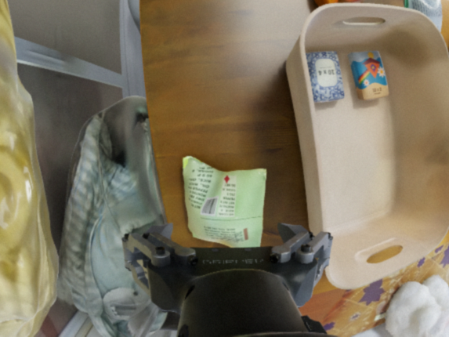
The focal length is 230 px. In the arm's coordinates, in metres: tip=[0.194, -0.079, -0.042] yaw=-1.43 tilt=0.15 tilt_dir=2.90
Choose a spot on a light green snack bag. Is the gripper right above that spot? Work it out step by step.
Light green snack bag: at (233, 214)
Spot straight below the gripper: (225, 215)
Error right in the picture ≈ 0.008 m
Error up in the picture ≈ 0.003 m
Picture right, in the arm's axes = (cos(yaw), sin(yaw)) = (cos(-1.43), sin(-1.43)) = (0.140, -0.990)
Picture up, in the arm's axes = (-sin(yaw), cos(yaw)) = (0.990, 0.140)
Move = error right * picture right + error up * picture up = 0.008 * (0.140, -0.990) + 0.003 * (0.990, 0.140) = (0.004, -0.007) m
Goal = tip + move = (0.194, -0.079) + (0.004, -0.007) = (0.198, -0.086) m
Length of the move = sqrt(0.004^2 + (-0.007)^2) = 0.008 m
Lined up (within 0.02 m)? 0.008 < 0.02, so yes
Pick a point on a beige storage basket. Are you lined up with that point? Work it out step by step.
Beige storage basket: at (389, 166)
Spot straight below the gripper: (225, 215)
Error right in the picture ≈ 0.258 m
Error up in the picture ≈ 0.040 m
Picture right, in the arm's axes = (cos(yaw), sin(yaw)) = (cos(-1.43), sin(-1.43)) = (0.140, -0.990)
Picture up, in the arm's axes = (-sin(yaw), cos(yaw)) = (0.990, 0.140)
Move = error right * picture right + error up * picture up = 0.258 * (0.140, -0.990) + 0.040 * (0.990, 0.140) = (0.076, -0.250) m
Goal = tip + move = (0.194, -0.079) + (0.076, -0.250) = (0.270, -0.329) m
Length of the move = sqrt(0.076^2 + (-0.250)^2) = 0.261 m
Lined up (within 0.02 m)? 0.261 >= 0.02, so no
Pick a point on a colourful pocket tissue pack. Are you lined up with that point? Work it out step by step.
Colourful pocket tissue pack: at (363, 63)
Spot straight below the gripper: (225, 215)
Error right in the picture ≈ 0.183 m
Error up in the picture ≈ 0.186 m
Picture right, in the arm's axes = (cos(yaw), sin(yaw)) = (cos(-1.43), sin(-1.43)) = (0.140, -0.990)
Picture up, in the arm's axes = (-sin(yaw), cos(yaw)) = (0.990, 0.140)
Move = error right * picture right + error up * picture up = 0.183 * (0.140, -0.990) + 0.186 * (0.990, 0.140) = (0.210, -0.155) m
Goal = tip + move = (0.194, -0.079) + (0.210, -0.155) = (0.404, -0.234) m
Length of the move = sqrt(0.210^2 + (-0.155)^2) = 0.261 m
Lined up (within 0.02 m)? 0.261 >= 0.02, so no
